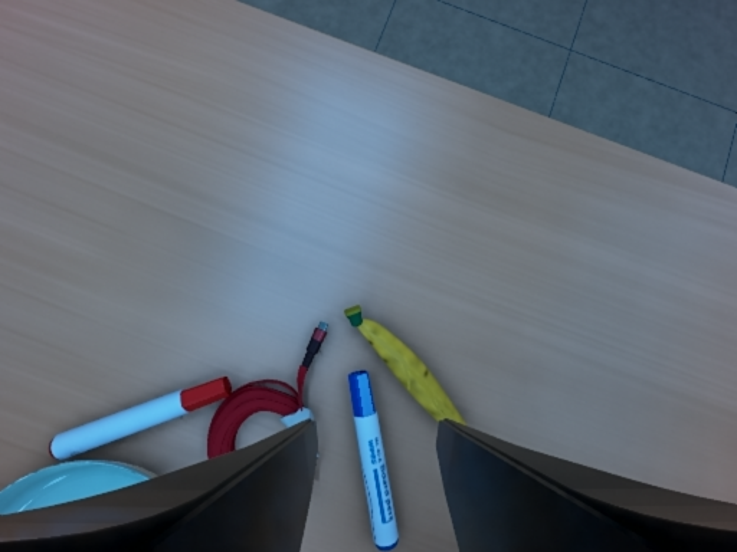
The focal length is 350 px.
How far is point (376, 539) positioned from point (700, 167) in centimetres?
148.4

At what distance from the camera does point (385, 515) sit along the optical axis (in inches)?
9.81

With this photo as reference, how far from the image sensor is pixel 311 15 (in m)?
1.12

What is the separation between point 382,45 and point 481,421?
1204 mm

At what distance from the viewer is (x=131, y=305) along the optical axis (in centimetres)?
27.5

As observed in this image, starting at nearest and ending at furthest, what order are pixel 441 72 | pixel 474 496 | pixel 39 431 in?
pixel 474 496 < pixel 39 431 < pixel 441 72

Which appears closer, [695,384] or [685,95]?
[695,384]

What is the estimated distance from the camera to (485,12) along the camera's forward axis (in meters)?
1.15

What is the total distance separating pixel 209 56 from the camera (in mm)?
301

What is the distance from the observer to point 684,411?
28.7 cm

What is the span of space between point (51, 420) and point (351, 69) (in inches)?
14.68

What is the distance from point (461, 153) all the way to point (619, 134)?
3.787ft

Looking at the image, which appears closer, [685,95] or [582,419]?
[582,419]

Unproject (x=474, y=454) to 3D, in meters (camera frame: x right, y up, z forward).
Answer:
(0.020, -0.035, 0.067)

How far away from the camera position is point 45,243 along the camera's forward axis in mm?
277

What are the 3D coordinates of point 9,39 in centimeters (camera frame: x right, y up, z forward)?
(-30.6, 20.2, 29.4)

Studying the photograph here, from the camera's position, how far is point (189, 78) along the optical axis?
0.978ft
